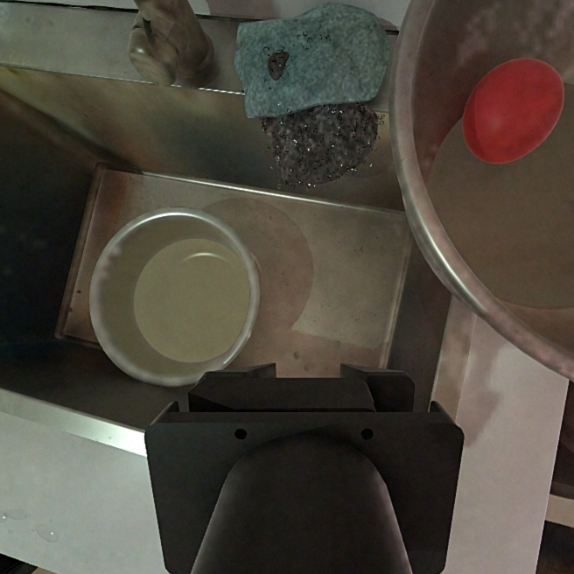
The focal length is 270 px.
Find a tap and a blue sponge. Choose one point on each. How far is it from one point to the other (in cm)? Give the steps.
Tap: pixel (158, 66), depth ≈ 24.4 cm
Blue sponge: pixel (312, 72), depth ≈ 23.6 cm
Offset in the image plane ≈ 13.7 cm
Depth offset = 24.4 - 23.6 = 0.8 cm
Straight-line distance = sqrt(offset in the image plane^2 + depth offset^2) = sqrt(13.7^2 + 0.8^2) = 13.7 cm
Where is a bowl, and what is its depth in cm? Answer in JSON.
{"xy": [180, 293], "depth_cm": 44.6}
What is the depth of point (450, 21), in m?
0.179
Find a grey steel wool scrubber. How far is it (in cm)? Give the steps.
Location: (338, 129)
Edge pixels: (274, 156), (377, 133)
Size in pixels = sqrt((377 - 274)^2 + (156 - 133)^2) = 106 px
Real size ≈ 10.4 cm
Depth = focal length * real size / size in pixels = 270 * 10.4 / 106 = 26.5 cm
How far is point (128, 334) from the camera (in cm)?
42.7
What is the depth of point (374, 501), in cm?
7.2
